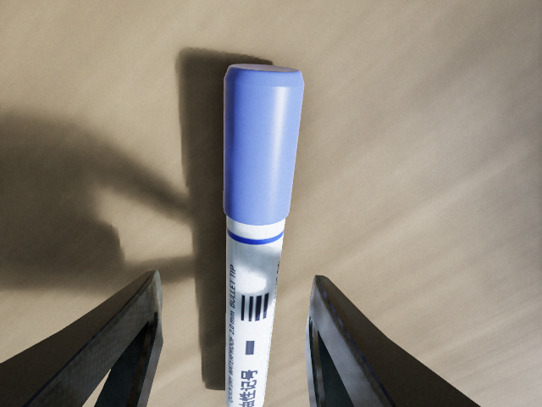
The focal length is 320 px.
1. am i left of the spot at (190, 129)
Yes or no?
No
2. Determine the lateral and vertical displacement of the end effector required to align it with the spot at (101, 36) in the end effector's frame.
It's 3.2 centimetres to the left and 6.9 centimetres up.
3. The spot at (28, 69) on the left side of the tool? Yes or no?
Yes
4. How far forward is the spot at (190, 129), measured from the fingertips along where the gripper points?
Around 2.1 centimetres to go.
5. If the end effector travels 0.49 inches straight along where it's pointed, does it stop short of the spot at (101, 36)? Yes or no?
Yes
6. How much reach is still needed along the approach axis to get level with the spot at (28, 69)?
I'd say 2.3 centimetres.
